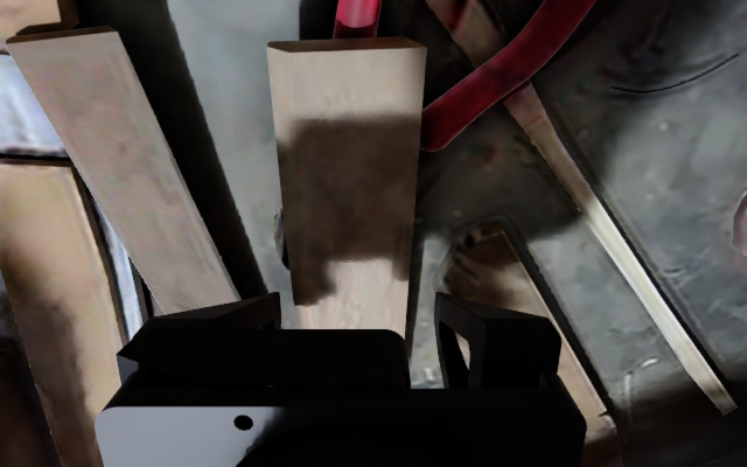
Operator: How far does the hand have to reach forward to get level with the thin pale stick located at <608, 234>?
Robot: 0.022 m
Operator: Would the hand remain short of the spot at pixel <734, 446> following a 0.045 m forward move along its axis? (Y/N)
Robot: Y
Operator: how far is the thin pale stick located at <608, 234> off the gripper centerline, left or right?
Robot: 0.114 m right
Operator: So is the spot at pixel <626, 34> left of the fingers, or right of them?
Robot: Right
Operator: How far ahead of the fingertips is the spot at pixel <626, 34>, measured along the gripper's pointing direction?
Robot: 0.005 m
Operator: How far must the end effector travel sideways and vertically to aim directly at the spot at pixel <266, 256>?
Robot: 0.041 m left and 0.017 m up
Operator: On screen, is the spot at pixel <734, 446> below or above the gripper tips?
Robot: Below
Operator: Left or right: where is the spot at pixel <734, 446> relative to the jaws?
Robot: Right
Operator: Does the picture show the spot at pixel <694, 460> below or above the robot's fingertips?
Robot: Below
